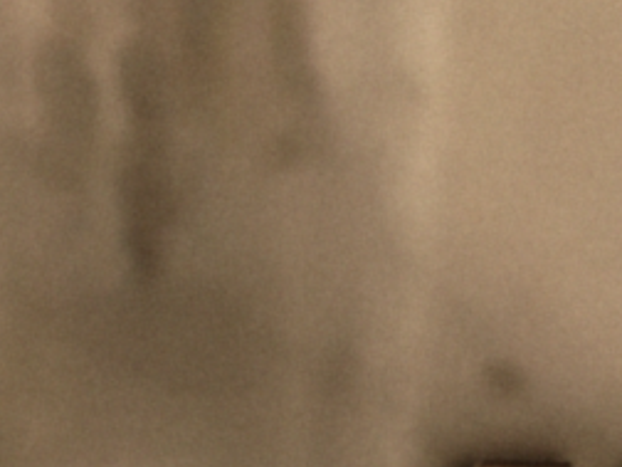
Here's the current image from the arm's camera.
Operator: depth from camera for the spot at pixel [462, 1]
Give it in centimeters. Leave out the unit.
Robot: 9.6
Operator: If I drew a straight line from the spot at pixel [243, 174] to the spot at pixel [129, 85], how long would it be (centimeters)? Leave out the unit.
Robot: 0.8
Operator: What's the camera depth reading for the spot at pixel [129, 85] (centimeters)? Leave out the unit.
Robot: 10.0
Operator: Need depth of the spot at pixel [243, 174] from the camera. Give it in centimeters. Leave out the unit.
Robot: 10.2
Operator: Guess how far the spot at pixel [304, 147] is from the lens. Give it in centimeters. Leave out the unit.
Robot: 10.1
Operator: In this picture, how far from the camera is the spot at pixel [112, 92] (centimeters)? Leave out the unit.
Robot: 10.1
